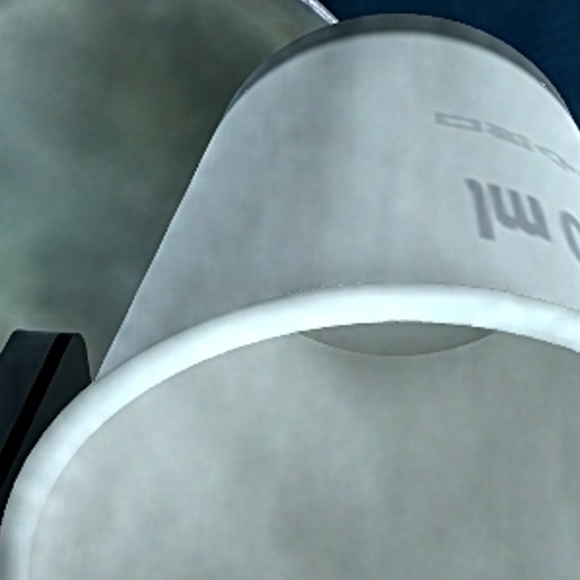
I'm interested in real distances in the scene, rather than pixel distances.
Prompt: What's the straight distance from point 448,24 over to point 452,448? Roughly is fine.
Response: 2 inches

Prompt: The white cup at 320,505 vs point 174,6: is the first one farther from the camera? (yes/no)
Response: no

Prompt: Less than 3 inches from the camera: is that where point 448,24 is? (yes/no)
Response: no

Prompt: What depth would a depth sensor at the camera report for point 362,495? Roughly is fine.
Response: 7 inches

